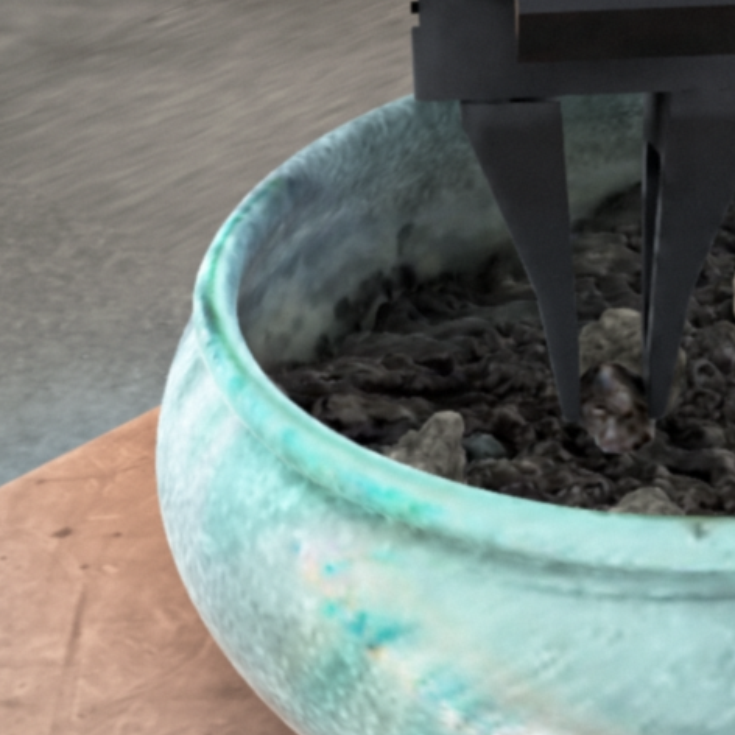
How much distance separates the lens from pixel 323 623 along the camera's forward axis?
0.435 metres

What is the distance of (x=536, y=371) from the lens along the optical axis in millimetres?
552

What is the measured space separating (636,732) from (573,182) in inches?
9.52

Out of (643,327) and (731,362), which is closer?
(643,327)

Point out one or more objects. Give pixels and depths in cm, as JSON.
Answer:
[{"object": "small clod", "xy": [615, 425], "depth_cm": 48.4}]

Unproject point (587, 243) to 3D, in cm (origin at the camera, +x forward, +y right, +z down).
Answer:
(61.6, 6.1, -3.4)

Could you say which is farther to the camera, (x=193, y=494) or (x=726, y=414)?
(x=726, y=414)

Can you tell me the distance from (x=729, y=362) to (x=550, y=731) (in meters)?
0.165

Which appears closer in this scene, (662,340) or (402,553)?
(402,553)

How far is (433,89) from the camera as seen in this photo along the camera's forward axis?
454 millimetres

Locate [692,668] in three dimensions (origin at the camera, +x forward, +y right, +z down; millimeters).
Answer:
(405, 59, 54)

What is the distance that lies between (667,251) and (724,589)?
0.300ft

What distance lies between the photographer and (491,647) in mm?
415

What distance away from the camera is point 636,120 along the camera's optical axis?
0.607 m

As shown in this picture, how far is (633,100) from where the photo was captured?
1.961ft

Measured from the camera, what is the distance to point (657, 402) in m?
0.491

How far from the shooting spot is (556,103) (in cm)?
45.1
